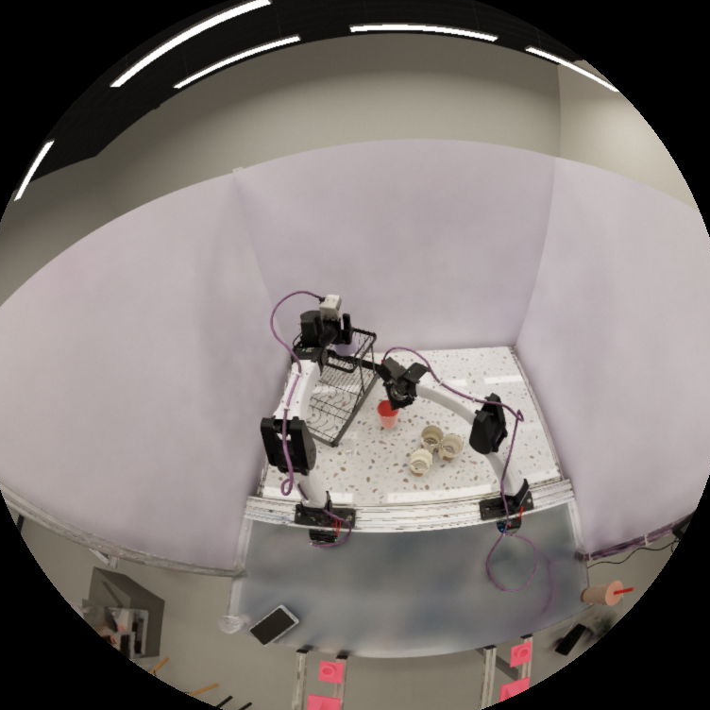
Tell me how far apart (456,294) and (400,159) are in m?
0.590

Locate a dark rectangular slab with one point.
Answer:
(273, 621)

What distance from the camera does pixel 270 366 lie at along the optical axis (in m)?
1.099

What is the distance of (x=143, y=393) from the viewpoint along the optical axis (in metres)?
0.424

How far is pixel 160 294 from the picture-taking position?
47.8 centimetres

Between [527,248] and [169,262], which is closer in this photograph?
[169,262]

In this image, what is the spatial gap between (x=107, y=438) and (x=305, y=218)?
2.926 ft

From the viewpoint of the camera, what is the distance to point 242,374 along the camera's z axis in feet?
2.826

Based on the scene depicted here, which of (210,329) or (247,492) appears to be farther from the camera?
(247,492)

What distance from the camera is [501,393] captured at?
3.258 ft

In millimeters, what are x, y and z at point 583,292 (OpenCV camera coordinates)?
(774, -212, 618)

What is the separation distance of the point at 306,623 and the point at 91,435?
75.5 cm

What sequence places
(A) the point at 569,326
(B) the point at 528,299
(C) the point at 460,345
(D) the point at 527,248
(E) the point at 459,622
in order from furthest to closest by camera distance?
(C) the point at 460,345 > (B) the point at 528,299 > (D) the point at 527,248 > (A) the point at 569,326 > (E) the point at 459,622

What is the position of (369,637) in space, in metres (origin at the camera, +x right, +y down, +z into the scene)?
(0.045, 0.807, 0.421)

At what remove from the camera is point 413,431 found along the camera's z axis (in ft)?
3.064

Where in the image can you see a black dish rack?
(357, 408)

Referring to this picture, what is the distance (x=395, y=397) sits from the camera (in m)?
0.793

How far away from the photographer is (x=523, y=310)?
40.95 inches

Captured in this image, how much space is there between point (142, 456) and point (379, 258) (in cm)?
97.4
